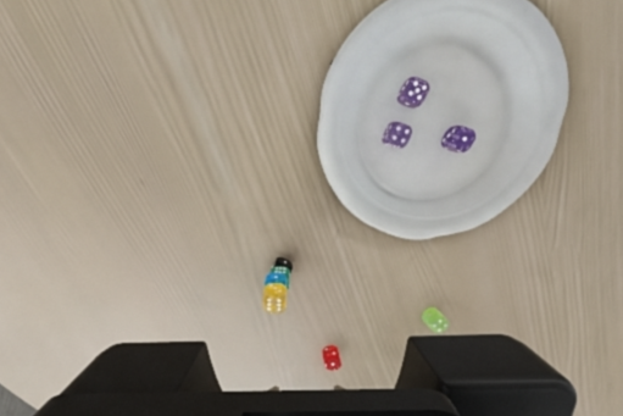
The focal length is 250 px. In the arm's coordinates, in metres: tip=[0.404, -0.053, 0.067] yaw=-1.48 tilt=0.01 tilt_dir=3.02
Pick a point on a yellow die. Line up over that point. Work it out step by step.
Yellow die: at (271, 294)
Where the gripper would land: (302, 305)
Error right in the image ≈ -0.019 m
Error up in the image ≈ 0.048 m
Image right, in the arm's axes = (cos(yaw), sin(yaw)) = (cos(-1.48), sin(-1.48)) = (0.091, -0.996)
Image up, in the arm's axes = (-sin(yaw), cos(yaw)) = (0.996, 0.091)
Move = error right · image right + error up · image up = -0.019 · (0.091, -0.996) + 0.048 · (0.996, 0.091) = (0.046, 0.023) m
Goal = tip + move = (0.404, -0.053) + (0.046, 0.023) = (0.450, -0.030) m
Distance to move = √(0.046² + 0.023²) = 0.051 m
Lined up to begin with (within 0.02 m)? 0.051 ≥ 0.02, so no
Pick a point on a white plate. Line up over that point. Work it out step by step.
White plate: at (487, 33)
Where the gripper would land: (302, 305)
Error right in the image ≈ 0.120 m
Error up in the image ≈ 0.193 m
Image right, in the arm's axes = (cos(yaw), sin(yaw)) = (cos(-1.48), sin(-1.48)) = (0.091, -0.996)
Image up, in the arm's axes = (-sin(yaw), cos(yaw)) = (0.996, 0.091)
Move = error right · image right + error up · image up = 0.120 · (0.091, -0.996) + 0.193 · (0.996, 0.091) = (0.203, -0.102) m
Goal = tip + move = (0.404, -0.053) + (0.203, -0.102) = (0.607, -0.155) m
Distance to move = √(0.203² + (-0.102)²) = 0.227 m
Lined up to begin with (within 0.02 m)? 0.227 ≥ 0.02, so no
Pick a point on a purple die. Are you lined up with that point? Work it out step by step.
Purple die: at (398, 139)
Where the gripper would land: (302, 305)
Error right in the image ≈ 0.066 m
Error up in the image ≈ 0.133 m
Image right, in the arm's axes = (cos(yaw), sin(yaw)) = (cos(-1.48), sin(-1.48)) = (0.091, -0.996)
Image up, in the arm's axes = (-sin(yaw), cos(yaw)) = (0.996, 0.091)
Move = error right · image right + error up · image up = 0.066 · (0.091, -0.996) + 0.133 · (0.996, 0.091) = (0.138, -0.054) m
Goal = tip + move = (0.404, -0.053) + (0.138, -0.054) = (0.542, -0.107) m
Distance to move = √(0.138² + (-0.054)²) = 0.148 m
Lined up (within 0.02 m)? 0.148 ≥ 0.02, so no
